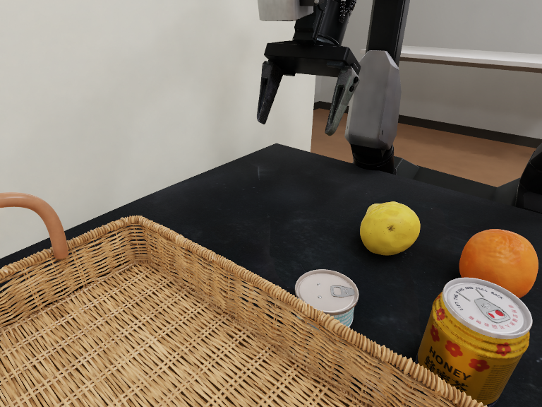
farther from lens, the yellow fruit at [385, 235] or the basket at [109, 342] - The yellow fruit.
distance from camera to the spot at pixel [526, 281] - 35.1 centimeters.
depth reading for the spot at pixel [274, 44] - 42.5 centimeters.
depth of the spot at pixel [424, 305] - 37.6 centimeters.
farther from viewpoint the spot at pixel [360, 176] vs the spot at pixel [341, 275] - The spot at pixel [360, 176].
